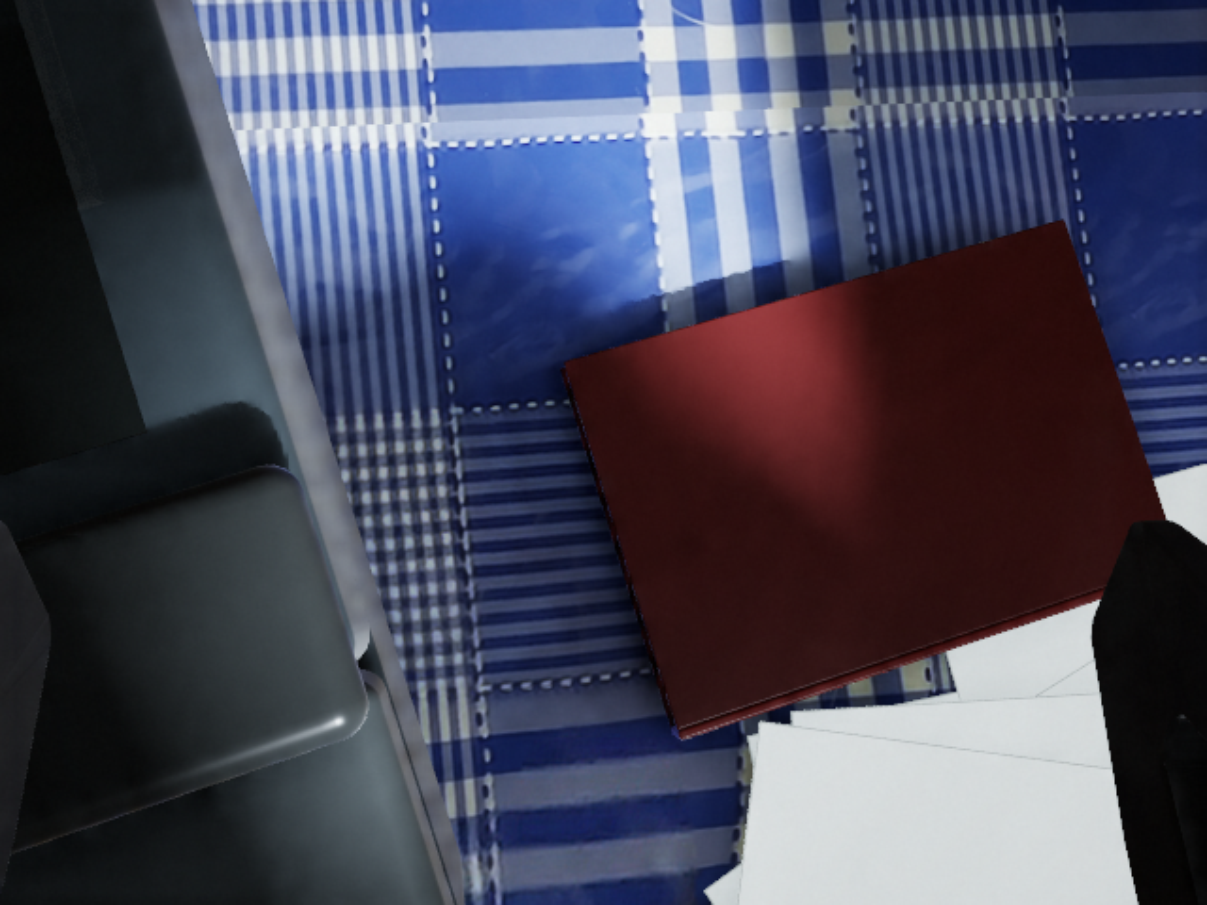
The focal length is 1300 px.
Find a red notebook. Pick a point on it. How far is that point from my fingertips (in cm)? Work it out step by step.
Where the fingertips would meet: at (570, 570), depth ≈ 10.5 cm
Red notebook: at (851, 487), depth ≈ 35.4 cm
Ahead = object depth - fingertip depth = 35.4 - 10.5 = 24.9 cm
Right of the fingertips ≈ 7.0 cm
Down from the fingertips ≈ 0.0 cm
Straight-line distance = sqrt(ahead^2 + right^2 + down^2) = sqrt(24.9^2 + 7.0^2 + 0.0^2) = 25.9 cm
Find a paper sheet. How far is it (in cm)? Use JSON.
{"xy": [953, 726], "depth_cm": 35.9}
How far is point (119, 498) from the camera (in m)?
0.197
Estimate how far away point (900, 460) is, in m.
0.356
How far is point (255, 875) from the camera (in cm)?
20.8
